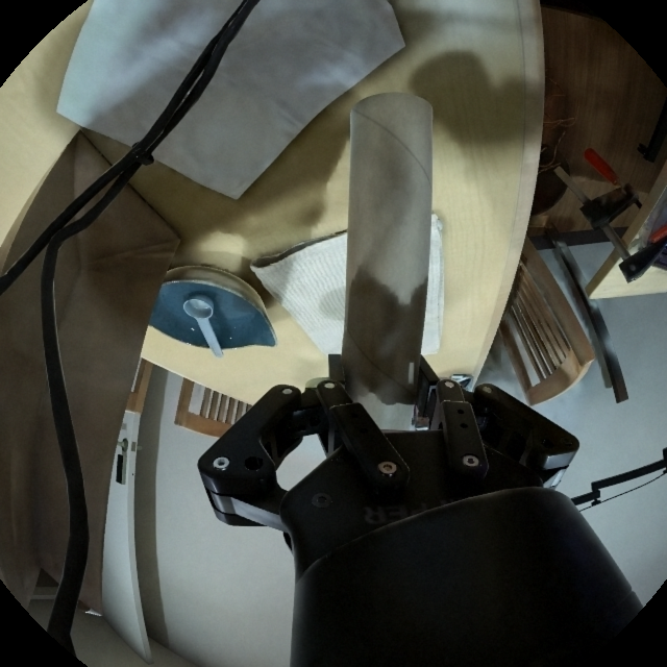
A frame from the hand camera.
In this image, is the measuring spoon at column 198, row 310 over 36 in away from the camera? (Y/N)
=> N
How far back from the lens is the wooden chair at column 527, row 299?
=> 26.9 in
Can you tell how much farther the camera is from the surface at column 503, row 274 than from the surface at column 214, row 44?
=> 11.2 in
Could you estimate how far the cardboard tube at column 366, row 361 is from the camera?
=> 5.3 in
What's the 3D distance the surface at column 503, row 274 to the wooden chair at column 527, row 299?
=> 18.6 in
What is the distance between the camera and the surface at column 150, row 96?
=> 5.0 in
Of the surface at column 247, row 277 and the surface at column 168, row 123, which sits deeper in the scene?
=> the surface at column 247, row 277
